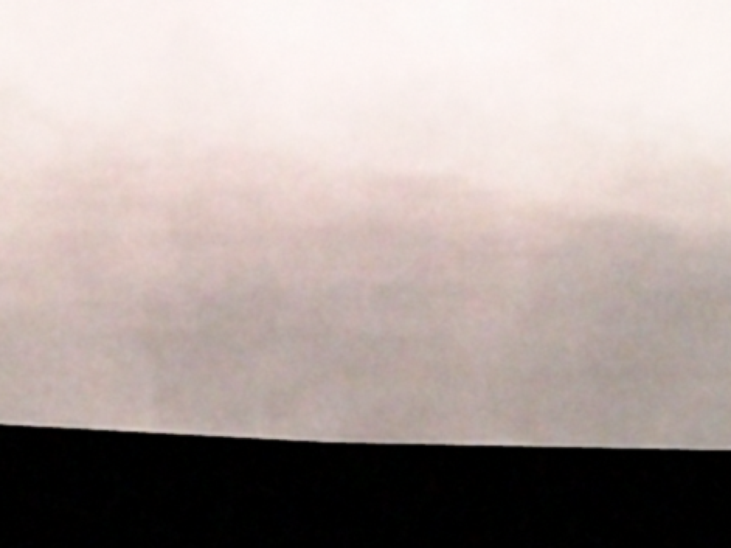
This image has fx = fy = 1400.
**distance camera the point at <98, 52>
I need it in centimetres. Round it.**
7

**What's the depth of the point at <382, 261> in this frame in centimetres? Round it.**
7

**Could you estimate how far the point at <187, 193> is from the camera in centimetres? Round it.**
7

